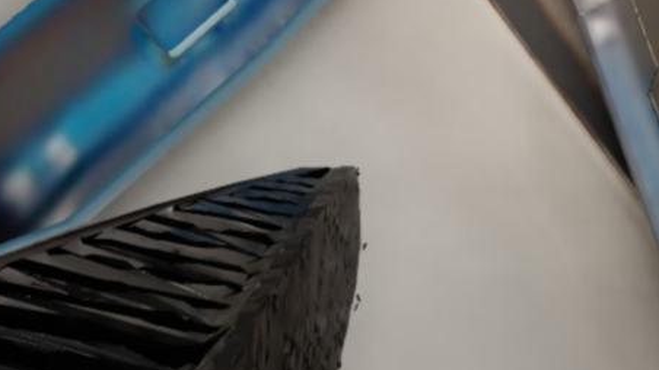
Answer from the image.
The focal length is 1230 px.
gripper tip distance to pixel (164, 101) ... 6.0 centimetres.
